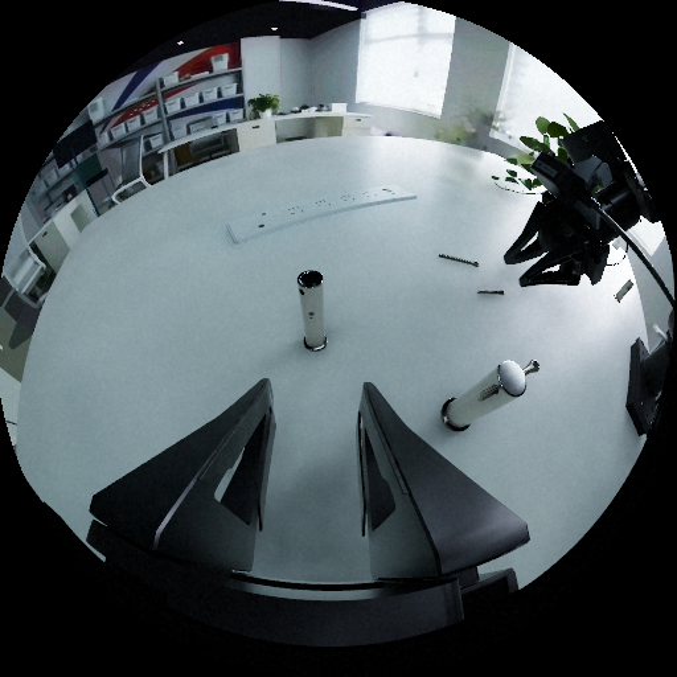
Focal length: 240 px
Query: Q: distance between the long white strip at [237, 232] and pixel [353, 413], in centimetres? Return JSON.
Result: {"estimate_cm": 24.6}
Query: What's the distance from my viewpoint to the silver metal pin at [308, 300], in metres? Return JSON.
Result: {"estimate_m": 0.127}
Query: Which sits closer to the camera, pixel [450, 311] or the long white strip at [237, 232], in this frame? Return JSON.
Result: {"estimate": "pixel [450, 311]"}
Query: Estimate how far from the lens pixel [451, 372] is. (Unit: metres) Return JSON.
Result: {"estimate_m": 0.165}
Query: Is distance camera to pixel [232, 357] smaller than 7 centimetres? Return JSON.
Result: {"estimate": false}
